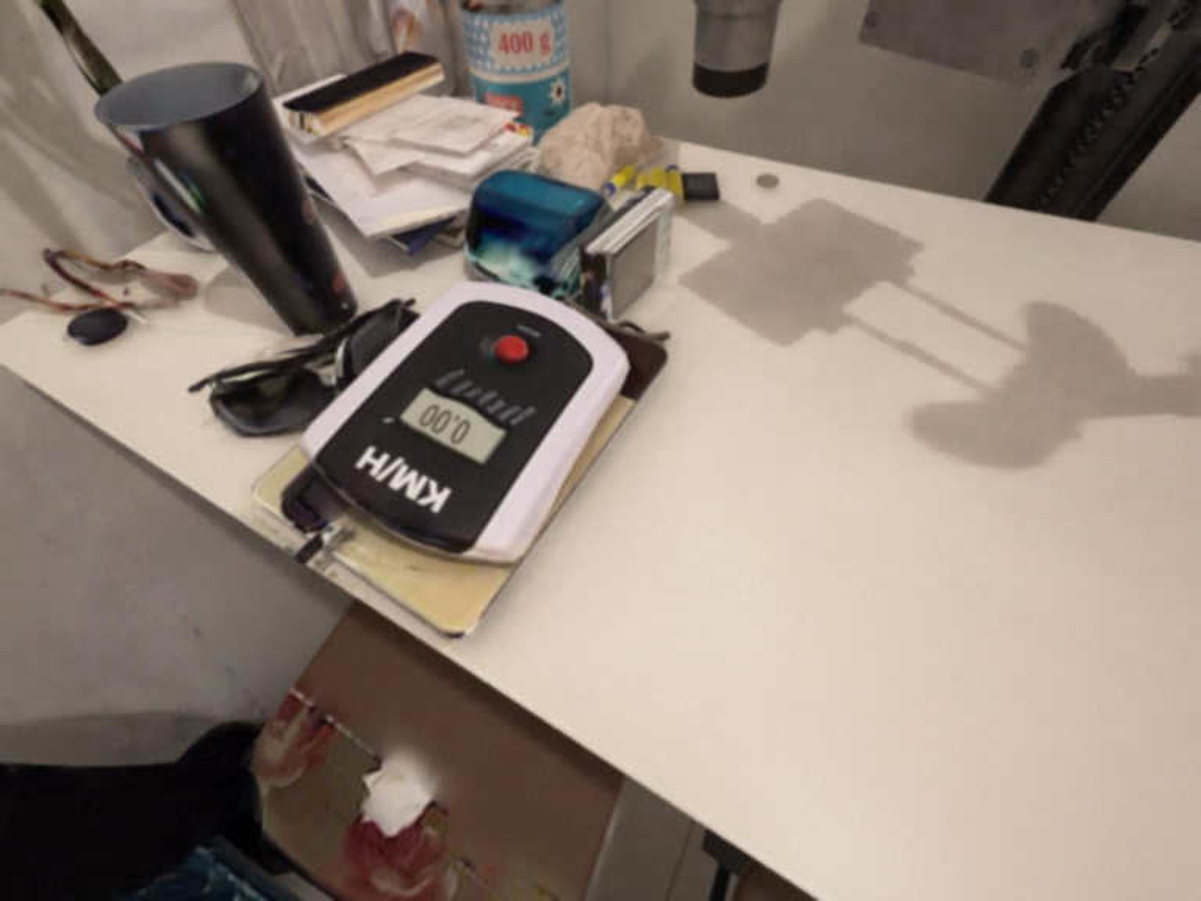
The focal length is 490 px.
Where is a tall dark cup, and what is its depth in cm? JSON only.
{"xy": [208, 166], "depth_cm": 24.1}
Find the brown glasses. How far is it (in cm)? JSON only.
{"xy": [175, 280], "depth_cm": 37.0}
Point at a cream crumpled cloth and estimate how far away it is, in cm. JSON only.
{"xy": [587, 133], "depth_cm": 44.1}
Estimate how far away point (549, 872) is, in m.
0.423
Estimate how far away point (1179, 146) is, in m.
0.717
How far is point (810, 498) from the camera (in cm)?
26.0
